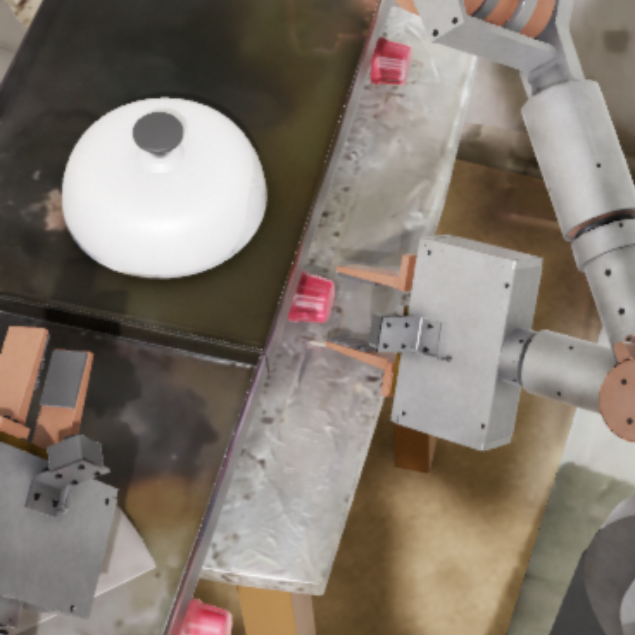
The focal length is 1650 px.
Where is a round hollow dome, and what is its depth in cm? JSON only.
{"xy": [128, 216], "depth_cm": 124.9}
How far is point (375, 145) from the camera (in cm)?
145.1
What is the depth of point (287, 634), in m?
1.338
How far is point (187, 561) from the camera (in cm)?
113.8
